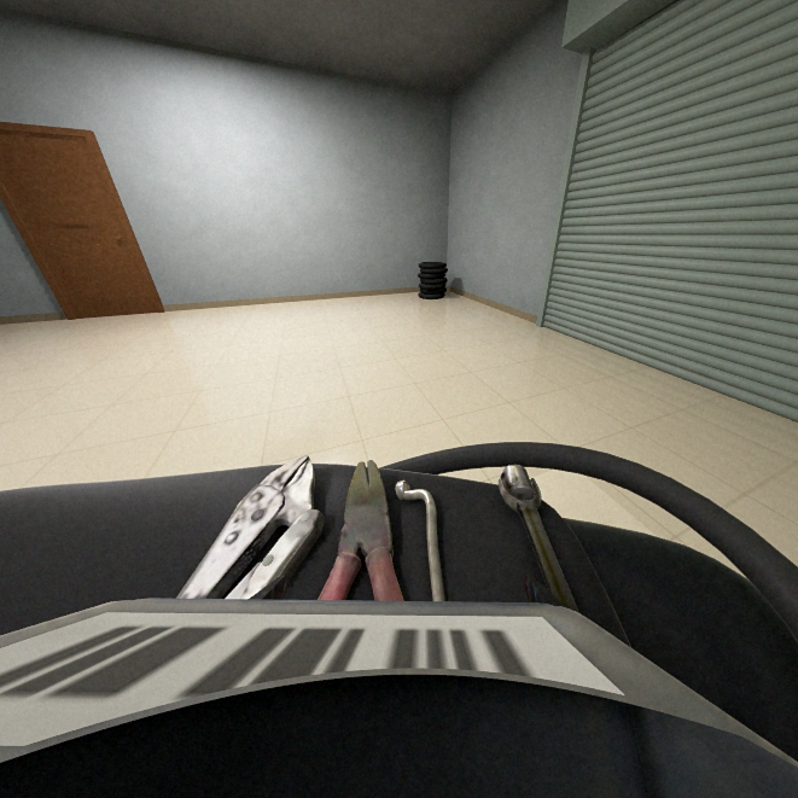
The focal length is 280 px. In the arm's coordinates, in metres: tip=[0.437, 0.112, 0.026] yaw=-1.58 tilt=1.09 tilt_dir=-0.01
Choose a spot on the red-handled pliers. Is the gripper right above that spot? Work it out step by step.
Red-handled pliers: pixel (372, 525)
Going straight down, the gripper lands at: (410, 621)
Gap right in the picture ~ -0.028 m
Gap up in the picture ~ 0.050 m
Picture right, in the arm's axes = (cos(yaw), sin(yaw)) = (cos(-1.58), sin(-1.58)) = (-0.009, -1.000)
Picture up, in the arm's axes = (-sin(yaw), cos(yaw)) = (1.000, -0.009)
Move = gap right * picture right + gap up * picture up = -0.028 * (-0.009, -1.000) + 0.050 * (1.000, -0.009) = (0.050, 0.028) m
New position = tip + move = (0.437, 0.112) + (0.050, 0.028) = (0.487, 0.140) m
Length of the move = sqrt(0.050**2 + 0.028**2) = 0.057 m
Lined up (within 0.02 m)? 0.057 >= 0.02, so no
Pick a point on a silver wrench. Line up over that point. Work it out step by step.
Silver wrench: pixel (402, 489)
Going straight down, the gripper lands at: (410, 621)
Gap right in the picture ~ -0.010 m
Gap up in the picture ~ 0.085 m
Picture right, in the arm's axes = (cos(yaw), sin(yaw)) = (cos(-1.58), sin(-1.58)) = (-0.009, -1.000)
Picture up, in the arm's axes = (-sin(yaw), cos(yaw)) = (1.000, -0.009)
Move = gap right * picture right + gap up * picture up = -0.010 * (-0.009, -1.000) + 0.085 * (1.000, -0.009) = (0.085, 0.009) m
New position = tip + move = (0.437, 0.112) + (0.085, 0.009) = (0.522, 0.121) m
Length of the move = sqrt(0.085**2 + 0.009**2) = 0.085 m
Lined up already (within 0.02 m)? 0.085 >= 0.02, so no
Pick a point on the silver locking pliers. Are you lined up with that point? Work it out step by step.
Silver locking pliers: pixel (236, 542)
Going straight down, the gripper lands at: (410, 621)
Gap right in the picture ~ -0.118 m
Gap up in the picture ~ 0.040 m
Picture right, in the arm's axes = (cos(yaw), sin(yaw)) = (cos(-1.58), sin(-1.58)) = (-0.009, -1.000)
Picture up, in the arm's axes = (-sin(yaw), cos(yaw)) = (1.000, -0.009)
Move = gap right * picture right + gap up * picture up = -0.118 * (-0.009, -1.000) + 0.040 * (1.000, -0.009) = (0.041, 0.118) m
New position = tip + move = (0.437, 0.112) + (0.041, 0.118) = (0.478, 0.230) m
Length of the move = sqrt(0.041**2 + 0.118**2) = 0.125 m
Lined up (within 0.02 m)? 0.125 >= 0.02, so no
